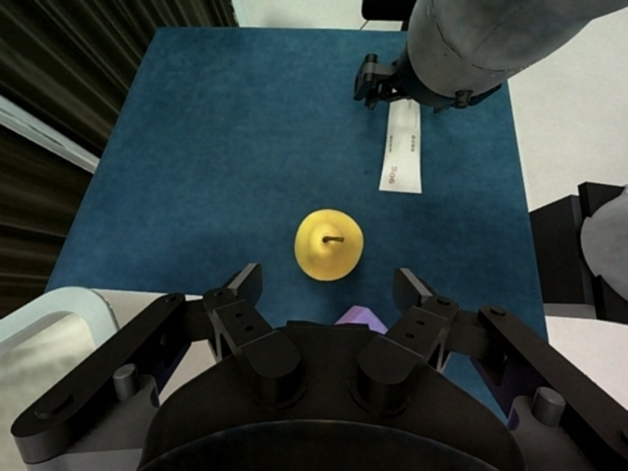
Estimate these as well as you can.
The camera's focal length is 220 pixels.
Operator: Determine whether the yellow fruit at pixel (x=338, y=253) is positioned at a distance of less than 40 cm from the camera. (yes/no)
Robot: Yes.
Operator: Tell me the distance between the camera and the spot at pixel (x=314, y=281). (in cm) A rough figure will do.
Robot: Along the camera's viewing axis, the spot at pixel (x=314, y=281) is 27 cm out.
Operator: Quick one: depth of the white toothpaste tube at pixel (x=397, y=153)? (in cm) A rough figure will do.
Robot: From the viewpoint of this photo, the white toothpaste tube at pixel (x=397, y=153) is 30 cm away.
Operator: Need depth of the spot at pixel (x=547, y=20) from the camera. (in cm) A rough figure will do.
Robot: The estimated depth of the spot at pixel (x=547, y=20) from the camera is 9 cm.
